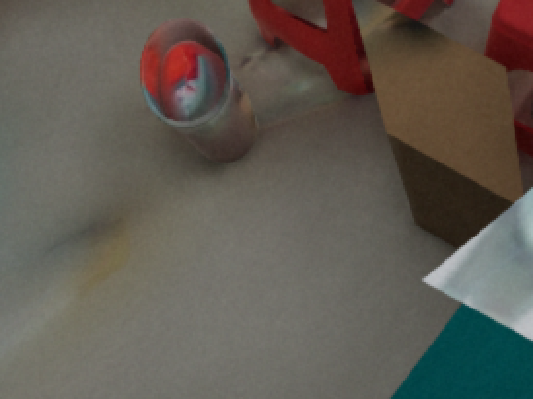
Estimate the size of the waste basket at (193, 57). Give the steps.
Actual size ≈ 36.9 cm
Edges: (159, 25), (230, 163)
Size in the image = √((230 − 159)² + (163 − 25)²) = 155 px
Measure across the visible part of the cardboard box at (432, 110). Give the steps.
Actual size ≈ 25.5 cm
Edges: (383, 123), (509, 90)
Size in the image = √((509 − 383)² + (123 − 90)²) = 130 px
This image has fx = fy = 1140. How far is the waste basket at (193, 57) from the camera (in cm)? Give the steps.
Distance = focal length × actual size / size in the image = 1140 × 36.9 / 155 = 271.4 cm
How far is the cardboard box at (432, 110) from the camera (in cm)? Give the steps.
Distance = focal length × actual size / size in the image = 1140 × 25.5 / 130 = 223.6 cm
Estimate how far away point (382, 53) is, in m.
2.337
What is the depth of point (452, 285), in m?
1.766
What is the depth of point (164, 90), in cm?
263.7
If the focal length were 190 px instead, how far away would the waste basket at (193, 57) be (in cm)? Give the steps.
Distance = focal length × actual size / size in the image = 190 × 36.9 / 155 = 45.2 cm
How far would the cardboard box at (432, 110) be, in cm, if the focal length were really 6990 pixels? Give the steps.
Distance = focal length × actual size / size in the image = 6990 × 25.5 / 130 = 1371.1 cm
